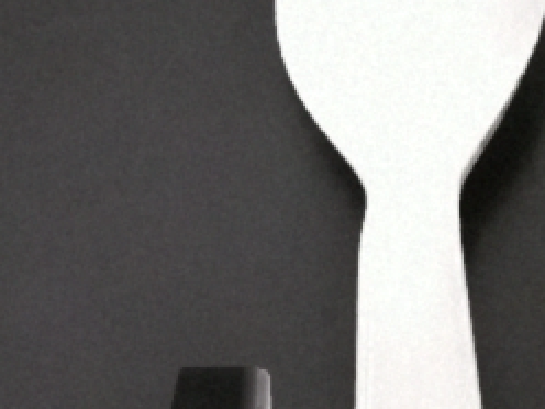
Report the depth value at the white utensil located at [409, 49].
The camera is separated from the white utensil located at [409, 49] by 20.3 centimeters.
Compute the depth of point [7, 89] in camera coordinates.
The z-distance from the camera to point [7, 89] is 20.3 centimeters.
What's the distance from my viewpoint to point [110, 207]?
The estimated depth of point [110, 207] from the camera is 19.4 centimeters.
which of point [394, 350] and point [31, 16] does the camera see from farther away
In terms of distance to the camera, between point [394, 350] and point [31, 16] the larger belongs to point [31, 16].
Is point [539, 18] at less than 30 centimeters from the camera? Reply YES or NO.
YES
